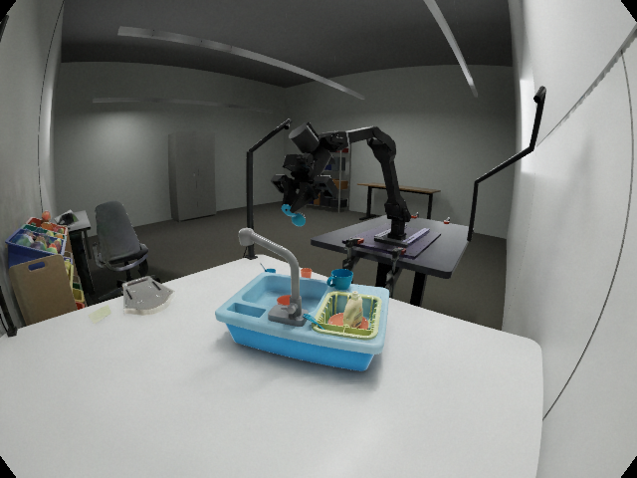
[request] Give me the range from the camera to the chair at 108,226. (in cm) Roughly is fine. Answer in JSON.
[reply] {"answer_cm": 157}
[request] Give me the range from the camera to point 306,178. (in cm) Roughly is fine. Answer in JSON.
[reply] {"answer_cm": 66}
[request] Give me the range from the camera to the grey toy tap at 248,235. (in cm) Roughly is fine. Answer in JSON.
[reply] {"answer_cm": 52}
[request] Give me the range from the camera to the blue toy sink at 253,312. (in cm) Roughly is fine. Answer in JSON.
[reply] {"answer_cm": 61}
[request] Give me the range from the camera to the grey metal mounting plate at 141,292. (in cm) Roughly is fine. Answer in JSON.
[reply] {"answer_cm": 77}
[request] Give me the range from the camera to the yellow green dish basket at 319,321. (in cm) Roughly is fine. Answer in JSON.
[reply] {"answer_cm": 55}
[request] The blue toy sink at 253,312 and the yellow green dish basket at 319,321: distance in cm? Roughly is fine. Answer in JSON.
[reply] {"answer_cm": 17}
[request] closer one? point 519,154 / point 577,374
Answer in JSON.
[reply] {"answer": "point 577,374"}
